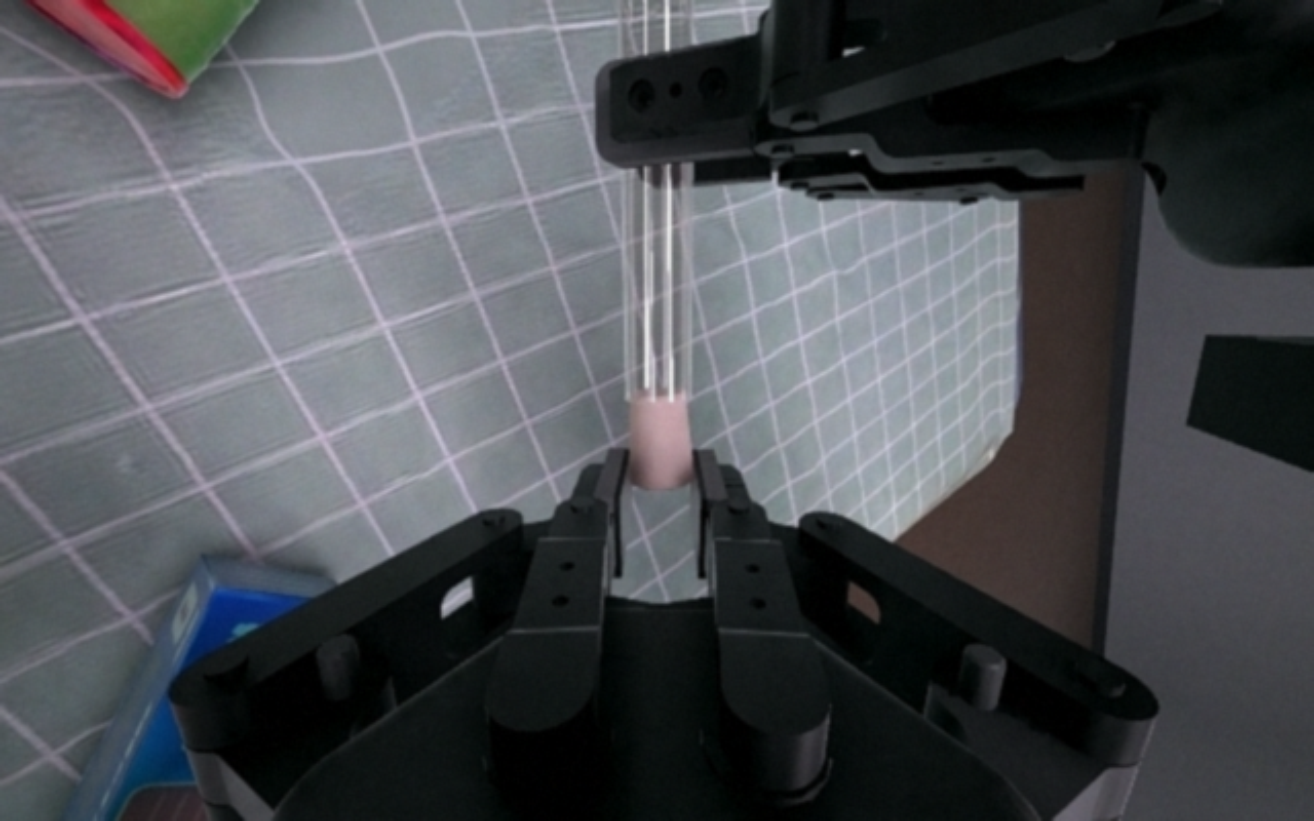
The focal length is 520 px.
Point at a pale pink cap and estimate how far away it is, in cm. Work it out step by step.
Location: (651, 436)
Endpoints: (661, 404), (661, 490)
Span in the image = 490 - 404 = 86 px
Actual span: about 2.4 cm
Distance from the camera = focal length * actual span / span in the image = 520 * 2.4 / 86 = 14.5 cm
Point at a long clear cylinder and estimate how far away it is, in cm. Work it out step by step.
Location: (662, 263)
Endpoints: (655, 166), (655, 404)
Span in the image = 404 - 166 = 238 px
Actual span: about 6.0 cm
Distance from the camera = focal length * actual span / span in the image = 520 * 6.0 / 238 = 13.1 cm
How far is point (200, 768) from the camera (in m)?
0.067
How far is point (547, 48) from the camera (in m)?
0.275
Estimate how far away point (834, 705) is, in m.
0.066
